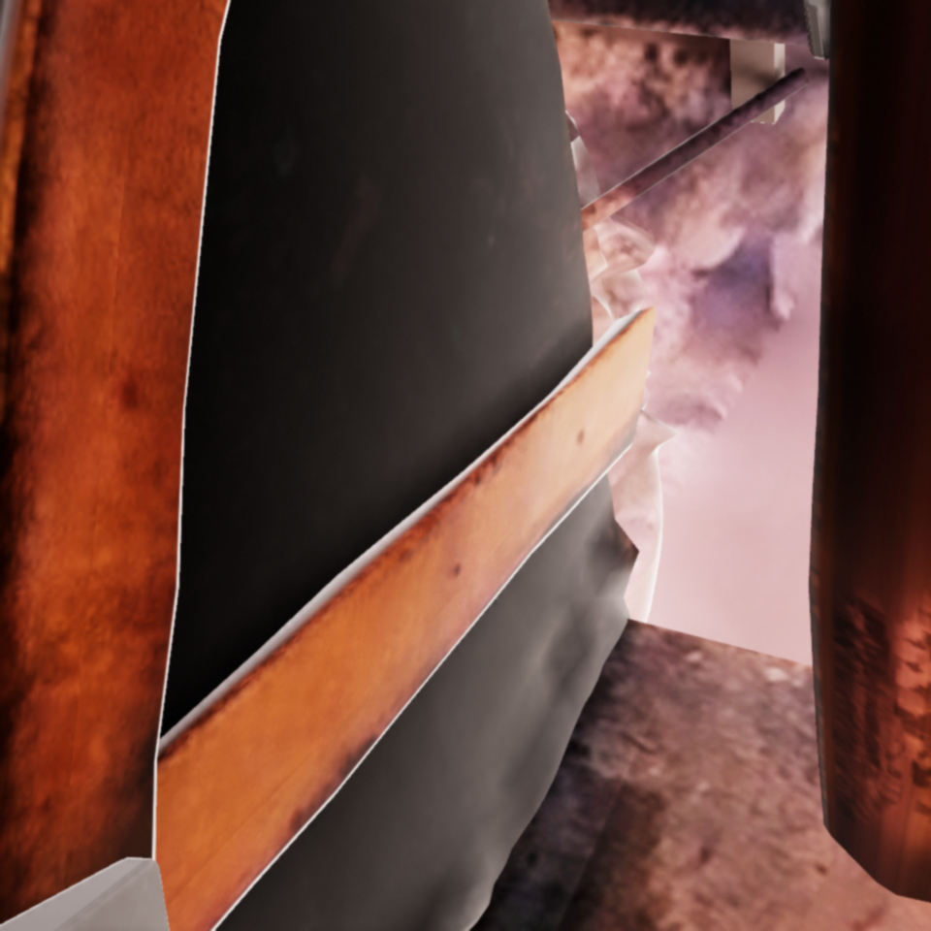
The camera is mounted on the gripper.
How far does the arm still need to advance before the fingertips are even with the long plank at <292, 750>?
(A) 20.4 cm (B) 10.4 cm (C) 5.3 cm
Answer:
A
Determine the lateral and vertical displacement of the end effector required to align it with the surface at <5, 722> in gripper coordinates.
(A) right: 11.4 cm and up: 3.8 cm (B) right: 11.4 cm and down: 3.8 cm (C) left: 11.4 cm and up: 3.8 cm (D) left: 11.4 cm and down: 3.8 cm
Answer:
D
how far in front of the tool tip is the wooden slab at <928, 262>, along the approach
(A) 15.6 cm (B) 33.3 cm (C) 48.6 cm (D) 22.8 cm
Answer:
A
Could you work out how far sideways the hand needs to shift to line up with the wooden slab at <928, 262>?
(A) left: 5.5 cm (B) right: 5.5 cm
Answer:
B
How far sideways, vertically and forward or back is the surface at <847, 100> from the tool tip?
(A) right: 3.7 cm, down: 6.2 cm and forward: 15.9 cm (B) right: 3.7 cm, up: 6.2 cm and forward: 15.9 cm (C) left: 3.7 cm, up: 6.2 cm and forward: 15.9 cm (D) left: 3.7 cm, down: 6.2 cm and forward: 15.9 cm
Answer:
B
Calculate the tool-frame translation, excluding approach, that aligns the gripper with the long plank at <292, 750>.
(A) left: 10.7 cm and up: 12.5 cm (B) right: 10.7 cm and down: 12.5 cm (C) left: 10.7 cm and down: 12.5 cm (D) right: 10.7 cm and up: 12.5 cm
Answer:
C
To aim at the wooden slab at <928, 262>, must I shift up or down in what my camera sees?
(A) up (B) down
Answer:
A
